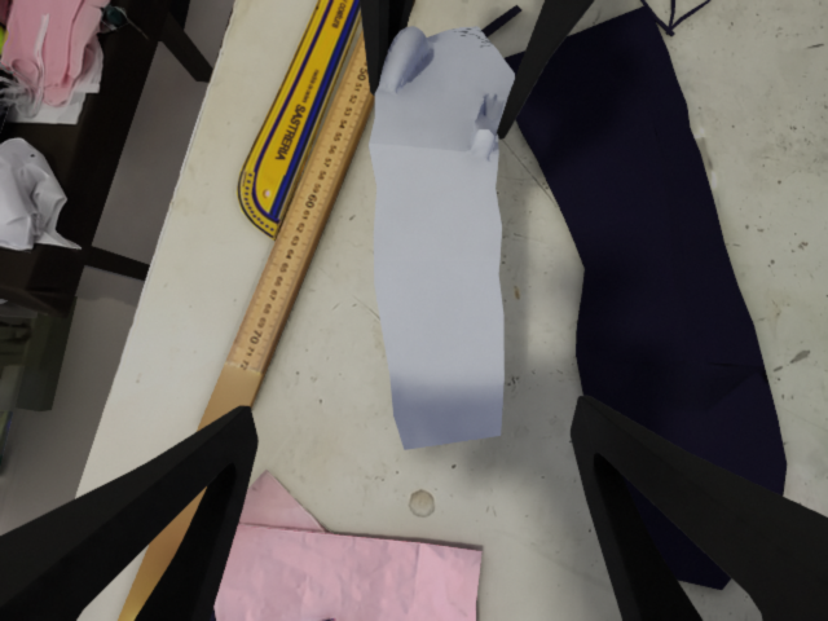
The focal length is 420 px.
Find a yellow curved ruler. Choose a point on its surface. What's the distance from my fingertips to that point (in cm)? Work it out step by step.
Where the fingertips would meet: pixel (413, 418), depth ≈ 11.6 cm
Yellow curved ruler: pixel (289, 139), depth ≈ 30.8 cm
Ahead = object depth - fingertip depth = 30.8 - 11.6 = 19.2 cm
Right of the fingertips ≈ -9.1 cm
Down from the fingertips ≈ -15.4 cm
Distance = sqrt(ahead^2 + right^2 + down^2) = sqrt(19.2^2 + (-9.1)^2 + (-15.4)^2) = 26.2 cm
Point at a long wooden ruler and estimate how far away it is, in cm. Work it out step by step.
Position in the image: (303, 220)
Edge pixels: (279, 230), (316, 246)
Apparent span = sqrt((316 - 279)^2 + (246 - 230)^2) = 40 px
True span ≈ 2.9 cm
Distance = focal length * true span / apparent span = 420 * 2.9 / 40 = 30.4 cm
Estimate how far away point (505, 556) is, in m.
0.272
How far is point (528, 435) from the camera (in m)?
0.280
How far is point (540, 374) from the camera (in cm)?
28.4
